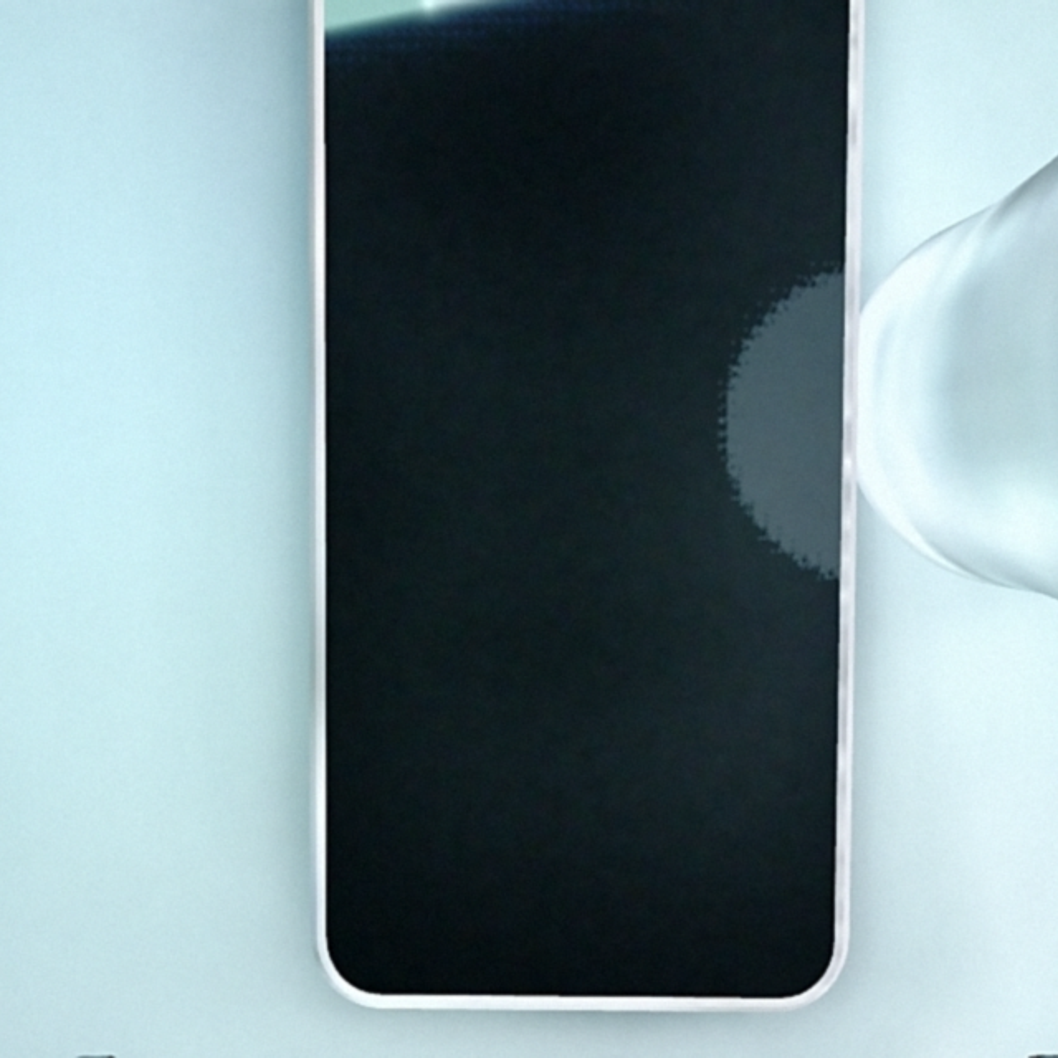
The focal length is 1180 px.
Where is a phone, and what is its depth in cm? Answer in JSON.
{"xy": [614, 240], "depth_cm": 16.1}
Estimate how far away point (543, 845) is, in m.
0.164
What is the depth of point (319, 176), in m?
0.161
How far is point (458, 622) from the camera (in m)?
0.163
